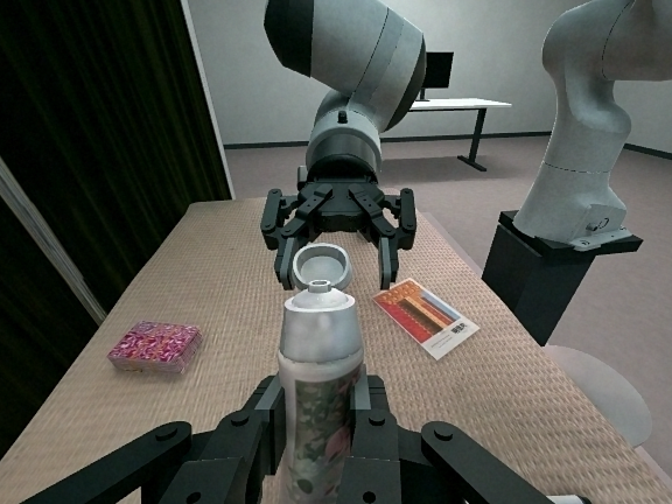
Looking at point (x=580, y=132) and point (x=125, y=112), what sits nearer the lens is point (x=580, y=132).
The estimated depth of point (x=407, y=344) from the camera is 371 mm.
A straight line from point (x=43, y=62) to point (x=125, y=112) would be 137 mm long.
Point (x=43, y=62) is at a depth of 573 mm.
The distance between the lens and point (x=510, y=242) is 604 mm.
